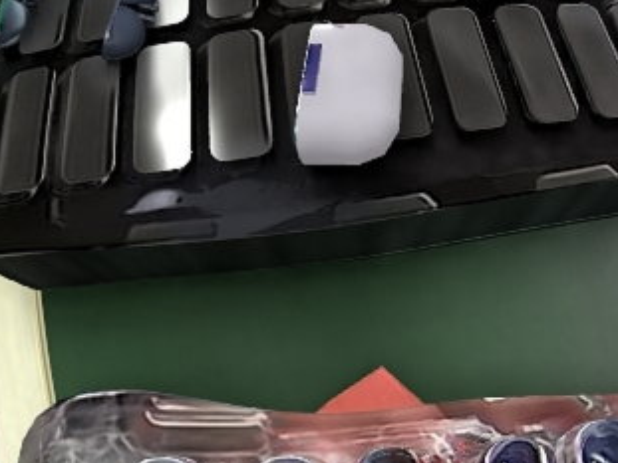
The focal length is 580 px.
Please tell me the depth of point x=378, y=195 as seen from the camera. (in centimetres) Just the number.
21.3

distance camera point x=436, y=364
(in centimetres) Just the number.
24.1

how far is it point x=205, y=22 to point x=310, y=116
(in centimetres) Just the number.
9.1

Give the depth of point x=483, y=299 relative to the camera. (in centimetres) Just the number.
24.9

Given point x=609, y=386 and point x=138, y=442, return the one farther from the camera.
point x=609, y=386

